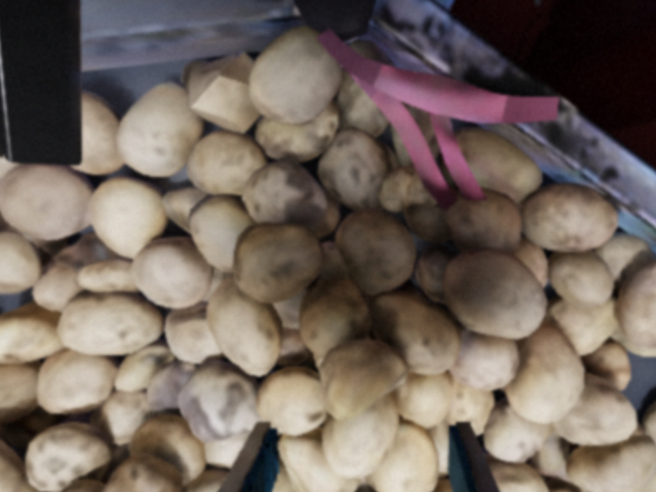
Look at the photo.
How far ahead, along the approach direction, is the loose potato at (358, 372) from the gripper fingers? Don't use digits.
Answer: Thirty-six millimetres
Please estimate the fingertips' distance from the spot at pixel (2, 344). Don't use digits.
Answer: Two hundred twenty-seven millimetres
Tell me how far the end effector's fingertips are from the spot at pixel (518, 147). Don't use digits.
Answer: One hundred ninety-nine millimetres
